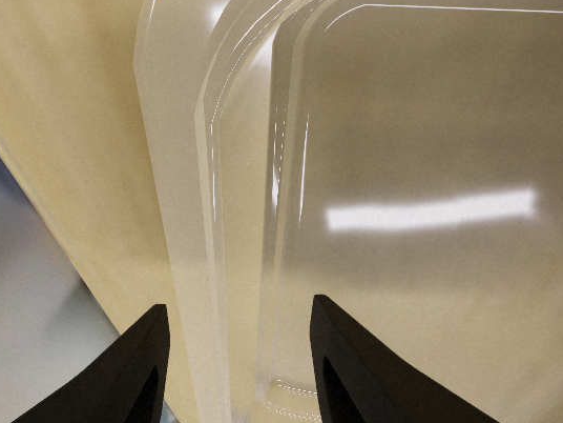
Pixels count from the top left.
Judging by eye, the spot at (134, 232) is 0.121 meters from the camera.
Of the spot at (157, 397) and the spot at (123, 187), the one with the larger depth is the spot at (123, 187).
In camera coordinates, the spot at (19, 54) has a depth of 0.086 meters.
Looking through the camera, the spot at (151, 320) is about 0.077 meters away.
The camera sees the spot at (103, 143) at a depth of 0.099 meters.
The spot at (320, 342) has a depth from the camera of 0.084 meters.
distance from the spot at (19, 54) to the spot at (151, 320) is roughly 0.078 meters
